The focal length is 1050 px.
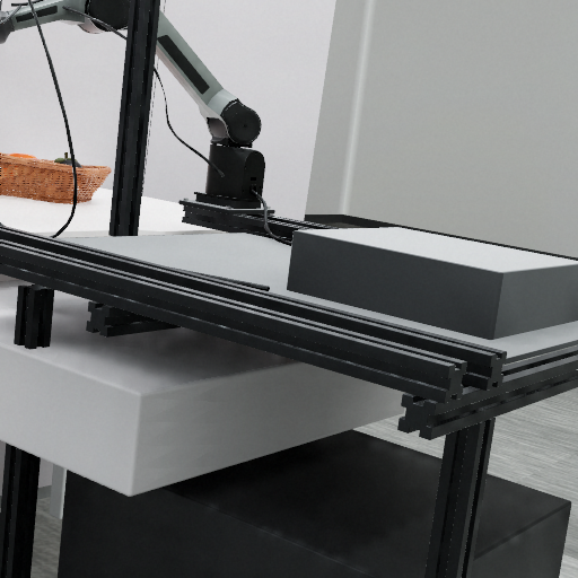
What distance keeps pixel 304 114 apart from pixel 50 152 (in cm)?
64.7

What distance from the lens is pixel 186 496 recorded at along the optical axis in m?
1.192

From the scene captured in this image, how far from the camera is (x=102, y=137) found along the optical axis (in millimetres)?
2412

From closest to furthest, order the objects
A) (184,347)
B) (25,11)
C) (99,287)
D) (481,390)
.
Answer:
1. (481,390)
2. (99,287)
3. (184,347)
4. (25,11)

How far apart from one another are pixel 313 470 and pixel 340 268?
314mm

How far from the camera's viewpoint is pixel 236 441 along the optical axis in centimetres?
124.4

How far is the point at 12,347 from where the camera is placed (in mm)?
1219

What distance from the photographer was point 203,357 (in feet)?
4.205

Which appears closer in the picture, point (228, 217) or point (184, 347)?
point (184, 347)

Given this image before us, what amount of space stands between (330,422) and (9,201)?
0.835 metres

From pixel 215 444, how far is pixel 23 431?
22.1 centimetres

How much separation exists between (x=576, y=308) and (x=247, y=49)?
1515 mm

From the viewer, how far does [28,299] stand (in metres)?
1.214

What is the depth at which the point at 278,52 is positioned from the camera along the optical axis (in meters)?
2.555

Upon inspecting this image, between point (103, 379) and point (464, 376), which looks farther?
point (103, 379)

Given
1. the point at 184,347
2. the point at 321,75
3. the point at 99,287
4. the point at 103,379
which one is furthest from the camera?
the point at 321,75

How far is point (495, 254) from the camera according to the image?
118.0 centimetres

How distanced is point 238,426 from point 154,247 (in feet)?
0.971

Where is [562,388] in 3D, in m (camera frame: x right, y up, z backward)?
(0.264, -0.096, -1.014)

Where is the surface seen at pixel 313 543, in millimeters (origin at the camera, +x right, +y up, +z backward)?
(25, -267, -1102)

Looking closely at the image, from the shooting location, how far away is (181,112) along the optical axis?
252.2 cm

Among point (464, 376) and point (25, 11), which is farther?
point (25, 11)

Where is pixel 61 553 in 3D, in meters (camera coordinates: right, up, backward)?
(-0.286, -0.333, -1.322)
